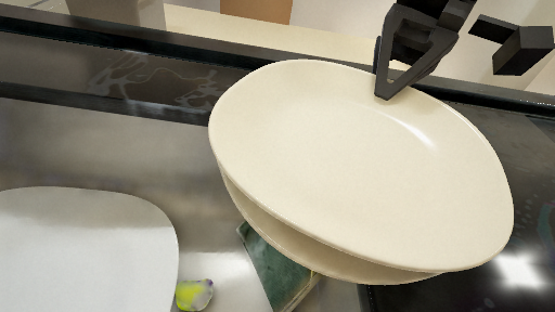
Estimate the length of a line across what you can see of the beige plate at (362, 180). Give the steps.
True size ≈ 19.5 cm
Edge pixels: (215, 105), (513, 224)
Size in pixels = √((513 - 215)² + (224 - 105)²) = 321 px
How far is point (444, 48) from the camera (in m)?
0.24
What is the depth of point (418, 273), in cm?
13.9
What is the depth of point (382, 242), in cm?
14.0
